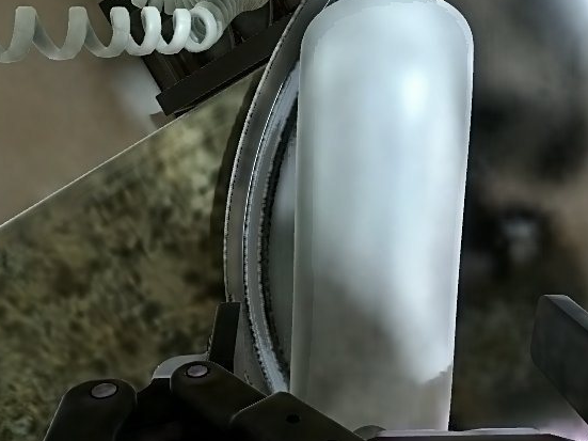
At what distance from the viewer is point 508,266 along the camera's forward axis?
0.604 feet

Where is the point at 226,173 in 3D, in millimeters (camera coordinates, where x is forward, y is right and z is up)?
(202, -26, 17)

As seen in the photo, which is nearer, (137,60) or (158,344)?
(158,344)

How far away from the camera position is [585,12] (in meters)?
0.168

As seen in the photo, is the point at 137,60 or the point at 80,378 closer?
the point at 80,378

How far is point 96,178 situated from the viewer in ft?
0.674

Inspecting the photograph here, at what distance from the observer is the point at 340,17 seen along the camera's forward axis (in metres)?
0.155

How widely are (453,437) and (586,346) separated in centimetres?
5.9

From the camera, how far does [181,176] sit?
20.3cm

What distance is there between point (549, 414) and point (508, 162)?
0.333 ft

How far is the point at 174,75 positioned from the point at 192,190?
697mm

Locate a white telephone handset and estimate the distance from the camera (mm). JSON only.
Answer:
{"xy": [351, 115], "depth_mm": 151}

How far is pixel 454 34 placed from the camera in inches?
6.02

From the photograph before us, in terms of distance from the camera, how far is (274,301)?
0.208 m

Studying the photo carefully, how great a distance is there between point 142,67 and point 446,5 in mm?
822

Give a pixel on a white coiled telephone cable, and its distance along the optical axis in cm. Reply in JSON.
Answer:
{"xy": [199, 13], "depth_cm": 18.1}

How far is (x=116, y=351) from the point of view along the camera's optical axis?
0.224 m

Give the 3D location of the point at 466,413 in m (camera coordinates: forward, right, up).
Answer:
(0.206, 0.069, -0.078)
